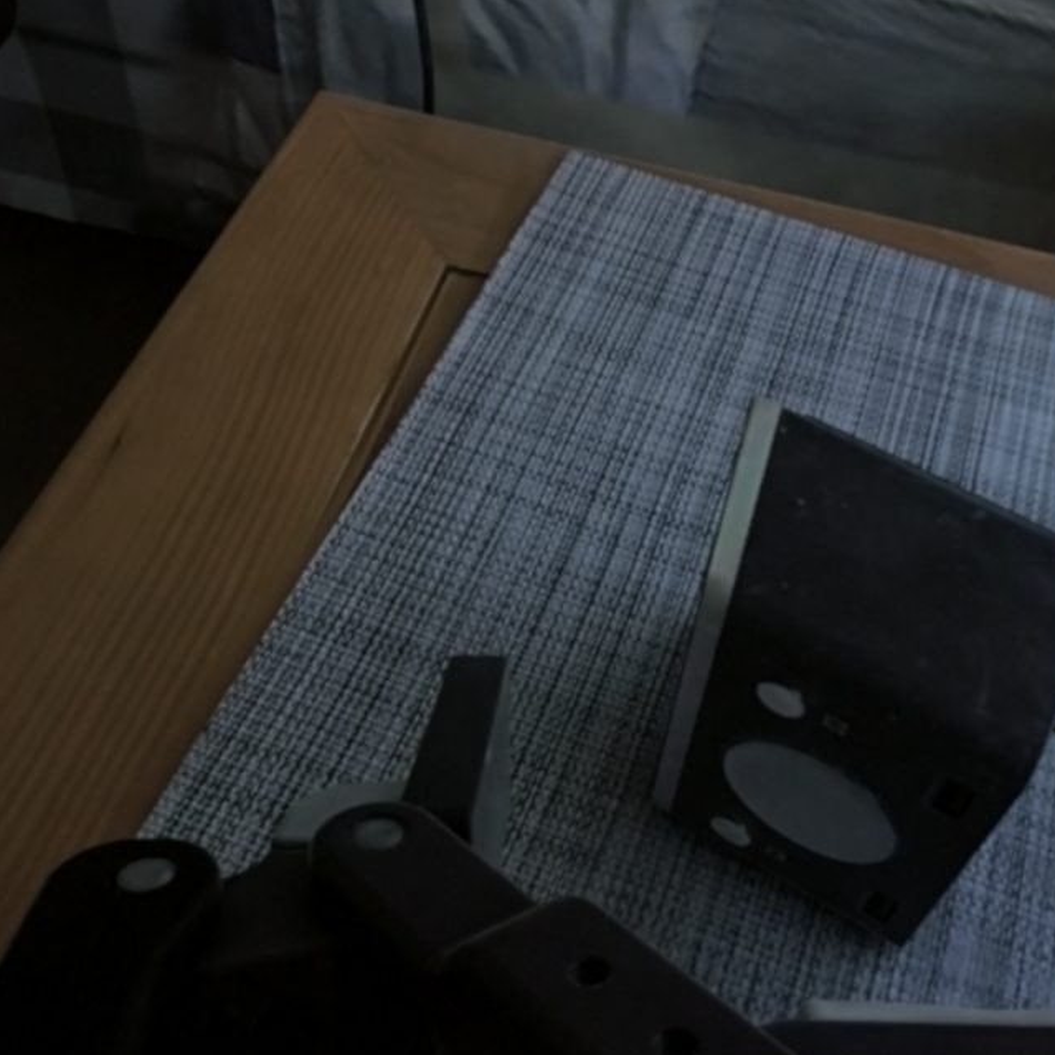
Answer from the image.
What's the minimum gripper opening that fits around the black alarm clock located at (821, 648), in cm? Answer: 6.8
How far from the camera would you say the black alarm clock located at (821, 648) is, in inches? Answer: 9.4
